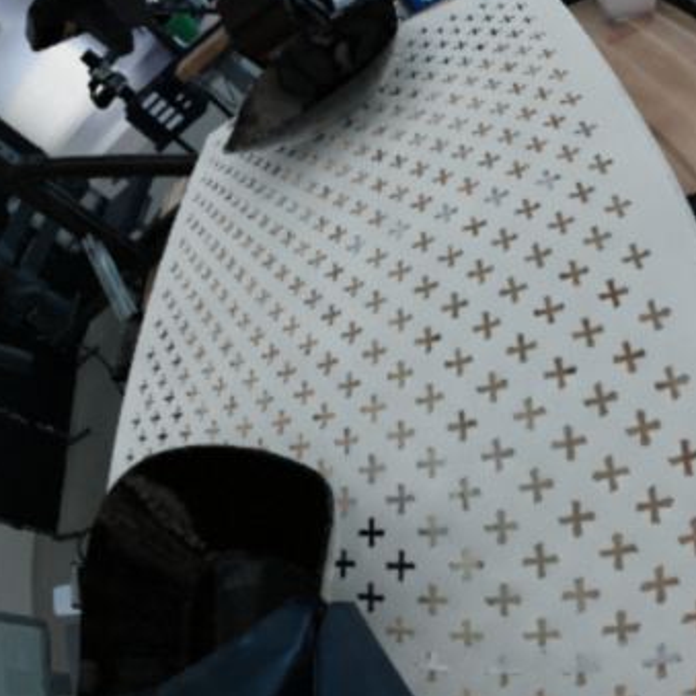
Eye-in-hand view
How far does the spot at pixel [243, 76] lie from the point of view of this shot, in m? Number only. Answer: 1.330
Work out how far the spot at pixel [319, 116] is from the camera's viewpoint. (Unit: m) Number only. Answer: 0.163
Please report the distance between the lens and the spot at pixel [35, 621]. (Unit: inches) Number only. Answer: 40.6
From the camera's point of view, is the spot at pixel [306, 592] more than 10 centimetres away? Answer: No.
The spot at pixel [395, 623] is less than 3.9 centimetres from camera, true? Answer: No.
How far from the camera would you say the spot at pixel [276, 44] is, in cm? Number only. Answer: 37.3
